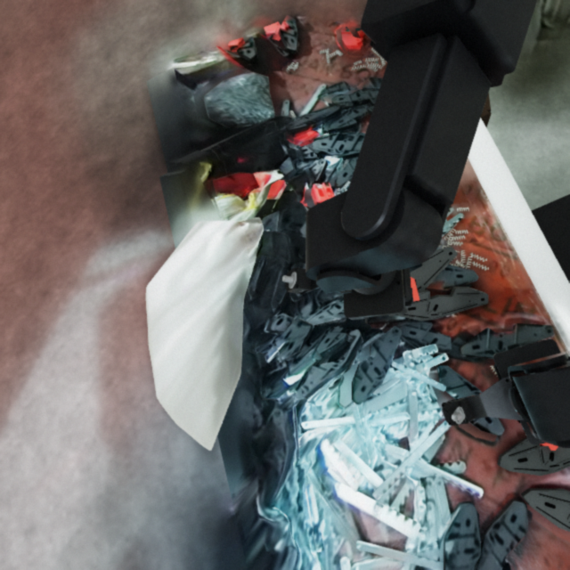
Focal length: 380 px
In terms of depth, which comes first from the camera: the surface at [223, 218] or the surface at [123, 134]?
The surface at [223, 218]
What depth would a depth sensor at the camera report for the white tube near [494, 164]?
Approx. 606 mm
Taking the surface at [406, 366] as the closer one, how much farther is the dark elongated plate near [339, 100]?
Approx. 169 mm
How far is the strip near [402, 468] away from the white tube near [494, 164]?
Approx. 479 mm
